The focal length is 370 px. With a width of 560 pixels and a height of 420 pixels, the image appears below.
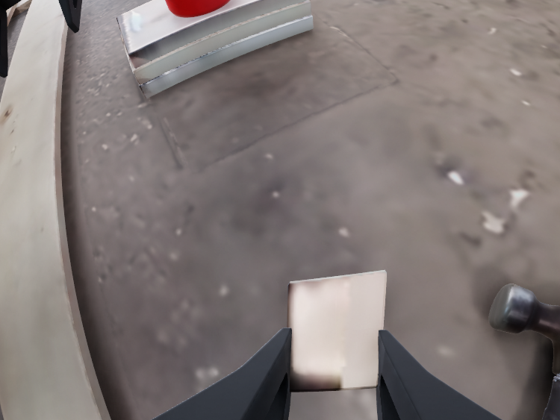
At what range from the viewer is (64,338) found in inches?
6.56

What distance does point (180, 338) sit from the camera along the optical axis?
186 mm

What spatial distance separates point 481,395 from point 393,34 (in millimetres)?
281

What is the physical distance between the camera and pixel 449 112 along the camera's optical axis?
9.16 inches

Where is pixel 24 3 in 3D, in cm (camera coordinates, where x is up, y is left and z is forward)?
(34.2, 44.7, 44.9)

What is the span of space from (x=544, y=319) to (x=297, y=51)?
10.20 inches

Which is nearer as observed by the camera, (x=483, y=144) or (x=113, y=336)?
(x=113, y=336)

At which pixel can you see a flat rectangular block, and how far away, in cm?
(164, 84), 27.3 cm

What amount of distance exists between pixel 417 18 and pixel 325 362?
313mm

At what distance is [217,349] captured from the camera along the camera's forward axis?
0.180 meters

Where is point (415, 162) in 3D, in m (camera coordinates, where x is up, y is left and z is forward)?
(0.030, -0.084, 0.217)

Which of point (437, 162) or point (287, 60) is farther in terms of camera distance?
point (287, 60)

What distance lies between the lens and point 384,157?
0.221m

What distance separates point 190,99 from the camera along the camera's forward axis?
26.9cm

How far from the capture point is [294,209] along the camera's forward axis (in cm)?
21.3

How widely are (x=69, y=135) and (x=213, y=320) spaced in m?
0.208

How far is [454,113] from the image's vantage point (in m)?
0.232

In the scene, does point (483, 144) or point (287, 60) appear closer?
point (483, 144)
